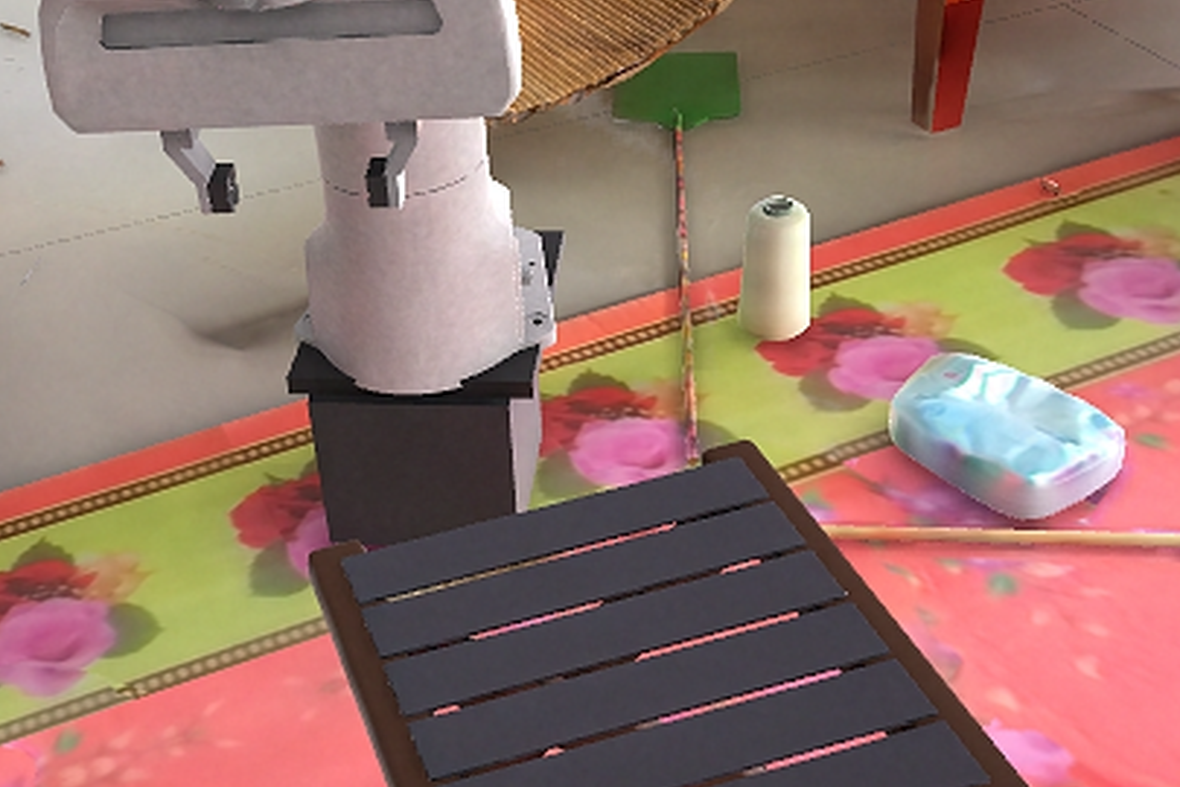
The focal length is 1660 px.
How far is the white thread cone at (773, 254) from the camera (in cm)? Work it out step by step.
True span ≈ 11.5 cm
Edges: (773, 198), (773, 341)
Apparent span = 341 - 198 = 143 px
Distance from the camera = focal length × true span / apparent span = 1660 × 11.5 / 143 = 133.5 cm
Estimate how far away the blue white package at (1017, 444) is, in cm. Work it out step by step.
True span ≈ 15.3 cm
Edges: (903, 387), (1100, 486)
Apparent span = √((1100 - 903)² + (486 - 387)²) = 220 px
Distance from the camera = focal length × true span / apparent span = 1660 × 15.3 / 220 = 115.4 cm
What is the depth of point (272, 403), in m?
1.374
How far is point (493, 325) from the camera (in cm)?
111.6
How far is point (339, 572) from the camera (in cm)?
82.0
